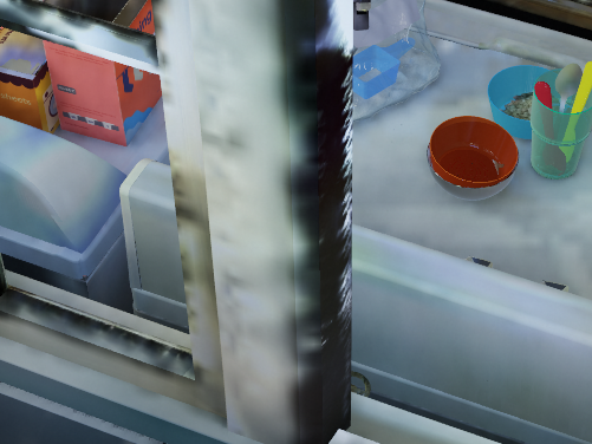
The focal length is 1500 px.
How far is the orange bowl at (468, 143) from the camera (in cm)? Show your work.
True size ≈ 11.6 cm
Opposite edges: (430, 151), (517, 151)
Apparent size = 517 − 430 = 87 px
Distance = focal length × true size ÷ apparent size = 1500 × 11.6 ÷ 87 = 200.0 cm
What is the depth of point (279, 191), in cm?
125.0
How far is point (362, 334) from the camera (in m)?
1.771
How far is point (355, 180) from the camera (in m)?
2.027
